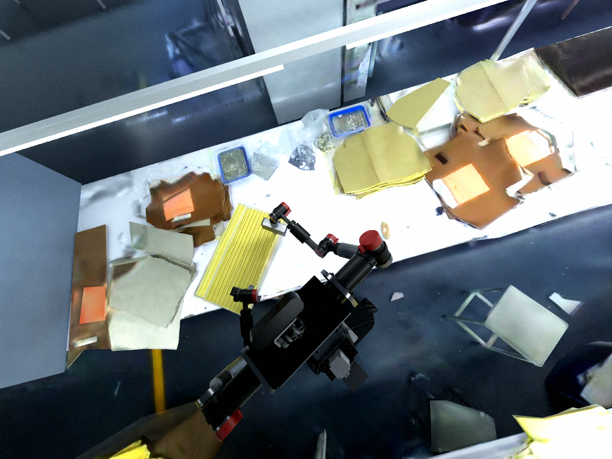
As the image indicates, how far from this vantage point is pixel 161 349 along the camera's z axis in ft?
6.85

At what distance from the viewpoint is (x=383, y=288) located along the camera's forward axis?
2.02 metres

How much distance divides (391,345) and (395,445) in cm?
67.2

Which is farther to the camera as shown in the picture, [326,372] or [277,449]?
[277,449]

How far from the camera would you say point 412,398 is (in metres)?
1.75

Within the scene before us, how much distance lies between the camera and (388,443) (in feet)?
5.54

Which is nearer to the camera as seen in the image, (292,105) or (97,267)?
(97,267)

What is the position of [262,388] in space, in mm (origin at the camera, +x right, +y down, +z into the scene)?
(-369, 1339, 1896)

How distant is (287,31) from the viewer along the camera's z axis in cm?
186.5

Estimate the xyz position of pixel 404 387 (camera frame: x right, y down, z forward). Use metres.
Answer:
(0.782, 1.249, 1.782)

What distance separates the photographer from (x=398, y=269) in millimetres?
2062

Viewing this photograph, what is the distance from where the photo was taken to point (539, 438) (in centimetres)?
101.1

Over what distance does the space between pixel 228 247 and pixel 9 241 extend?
1.22 m

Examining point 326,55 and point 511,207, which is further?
point 326,55

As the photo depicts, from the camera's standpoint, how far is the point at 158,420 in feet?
5.54

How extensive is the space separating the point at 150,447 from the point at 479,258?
107.50 inches

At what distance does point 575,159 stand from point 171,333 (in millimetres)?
2727
